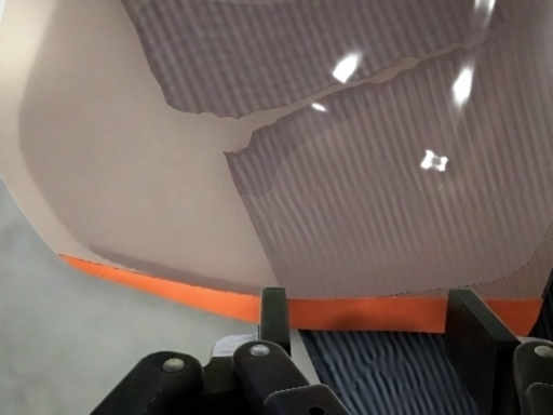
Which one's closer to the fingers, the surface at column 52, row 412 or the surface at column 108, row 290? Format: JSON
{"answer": "surface at column 108, row 290"}
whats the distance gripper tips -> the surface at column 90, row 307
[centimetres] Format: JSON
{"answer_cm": 8.7}
